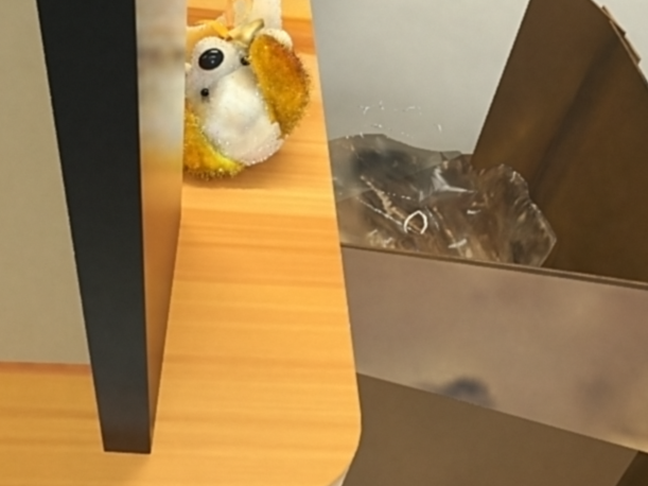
Of pixel column 194, row 29 and pixel column 517, row 363, the one with the larger depth is pixel column 517, row 363.
Pixel column 397, row 133 is at a depth of 1183 millimeters.
Between pixel column 638, row 25 and pixel column 130, row 294, the one that comes first in depth is pixel column 130, row 294.
The small plush dog at column 228, row 58 sits 202 millimeters from the camera.
Of the pair pixel column 224, row 69 and pixel column 629, row 455, the one farther out is pixel column 629, row 455.
The actual distance between the small plush dog at column 228, row 58 and pixel column 397, row 133 is close to 1002 millimeters.
